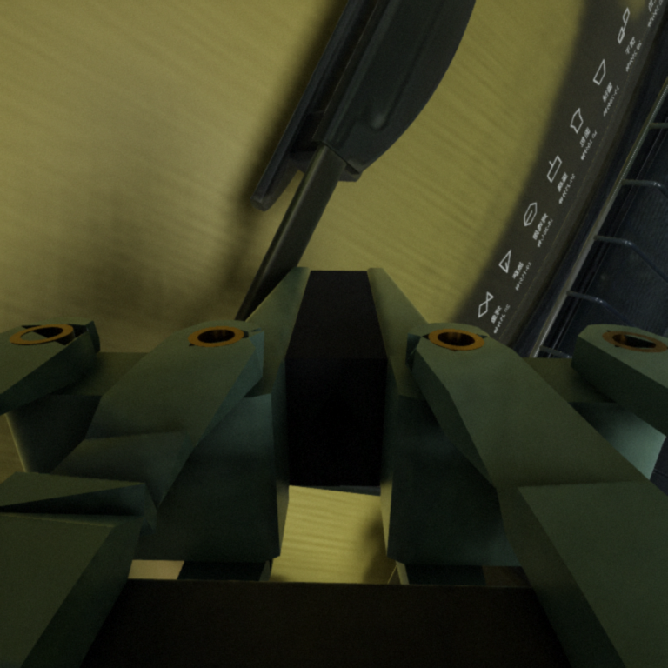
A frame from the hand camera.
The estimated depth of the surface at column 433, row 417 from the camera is 1.7 in.
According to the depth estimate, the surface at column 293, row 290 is 3.2 in from the camera.
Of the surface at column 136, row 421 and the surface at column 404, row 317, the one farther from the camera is the surface at column 404, row 317.
